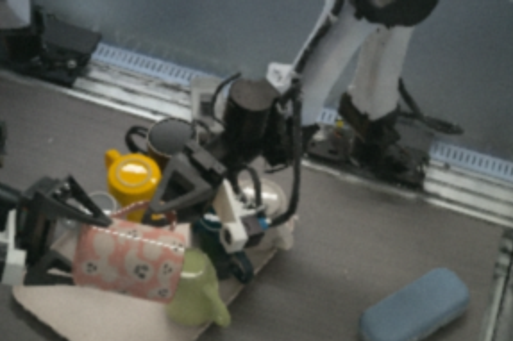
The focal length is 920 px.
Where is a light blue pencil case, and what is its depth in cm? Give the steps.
Position in the image: (447, 291)
Endpoints: (399, 289), (427, 335)
Size in pixels = √((427 − 399)² + (335 − 289)²) = 54 px
True size ≈ 8.0 cm
Depth = focal length × true size ÷ size in pixels = 920 × 8.0 ÷ 54 = 136.3 cm
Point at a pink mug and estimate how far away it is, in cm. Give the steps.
Position in the image: (108, 266)
Endpoints: (79, 235), (183, 258)
Size in pixels = √((183 − 79)² + (258 − 235)²) = 107 px
True size ≈ 12.2 cm
Depth = focal length × true size ÷ size in pixels = 920 × 12.2 ÷ 107 = 104.9 cm
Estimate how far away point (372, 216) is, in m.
1.472
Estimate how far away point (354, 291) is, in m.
1.399
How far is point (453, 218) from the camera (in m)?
1.480
